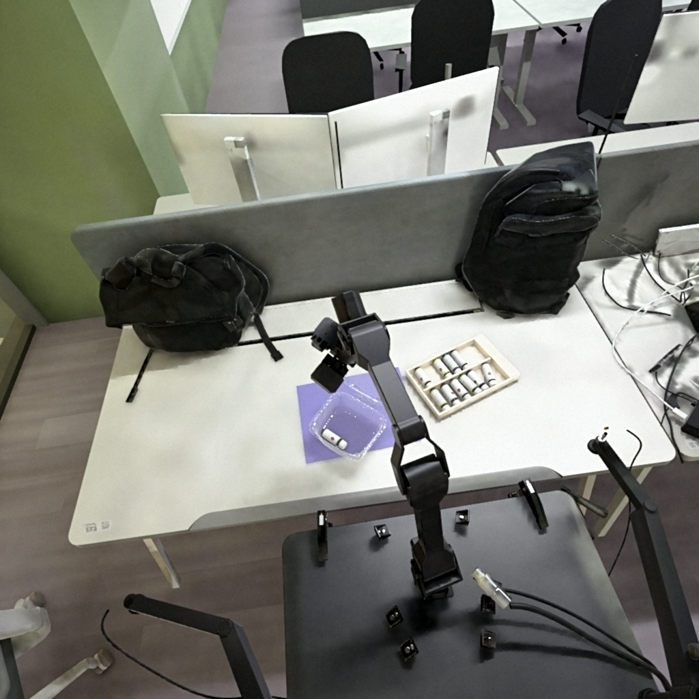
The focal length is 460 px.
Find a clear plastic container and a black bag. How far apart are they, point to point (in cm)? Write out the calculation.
Clear plastic container: pixel (345, 424), depth ~ 132.7 cm
Black bag: pixel (535, 237), depth ~ 136.7 cm
Difference across the image ~ 78.6 cm
Depth difference = 136.7 - 132.7 = 4.0 cm
Total distance = sqrt(difference across the image**2 + depth difference**2) = sqrt(78.6**2 + 4.0**2) = 78.7 cm
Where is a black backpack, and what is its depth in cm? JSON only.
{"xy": [179, 288], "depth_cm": 133.5}
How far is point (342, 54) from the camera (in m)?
2.277
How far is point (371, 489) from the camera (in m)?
1.205
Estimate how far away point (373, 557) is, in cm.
105.0
